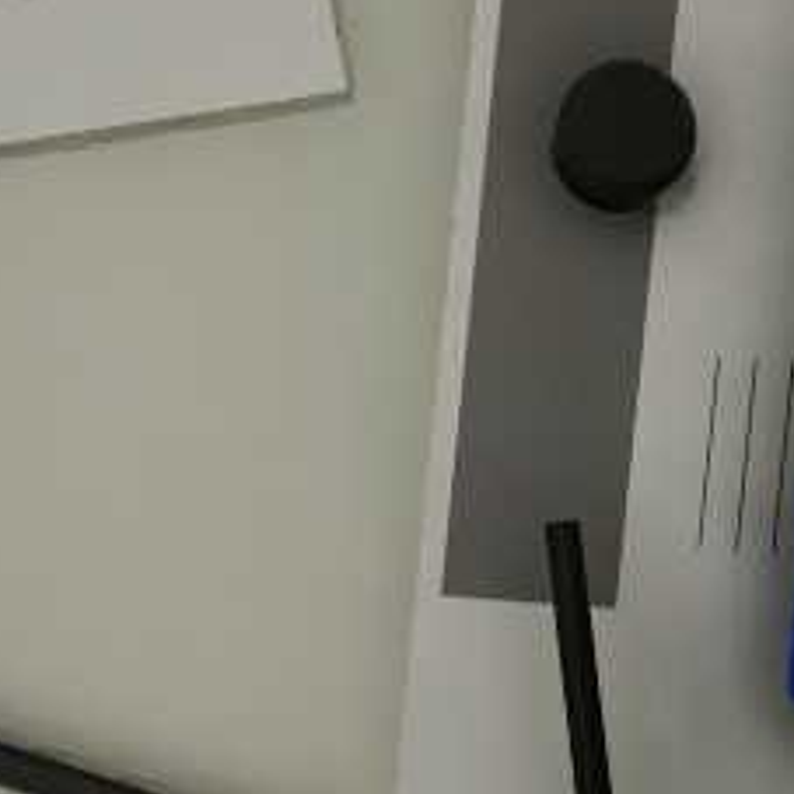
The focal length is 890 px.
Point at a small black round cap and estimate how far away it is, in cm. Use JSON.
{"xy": [613, 155], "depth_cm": 9.7}
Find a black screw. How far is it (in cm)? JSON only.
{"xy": [582, 697], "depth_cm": 7.2}
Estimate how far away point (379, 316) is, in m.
0.105
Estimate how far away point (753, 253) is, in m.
0.103
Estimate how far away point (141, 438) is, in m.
0.104
